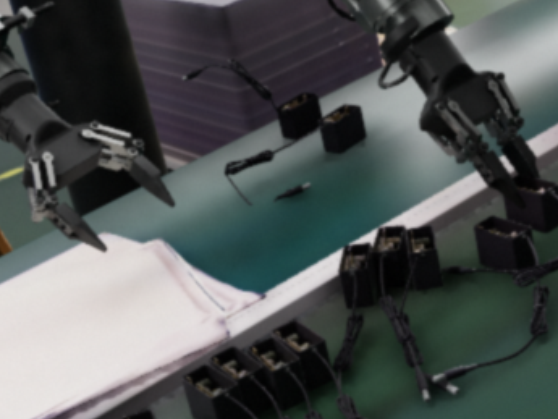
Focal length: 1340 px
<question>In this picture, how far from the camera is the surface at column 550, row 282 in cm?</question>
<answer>117</answer>
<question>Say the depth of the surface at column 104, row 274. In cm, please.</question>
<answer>136</answer>
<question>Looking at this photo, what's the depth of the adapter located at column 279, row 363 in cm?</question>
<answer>107</answer>
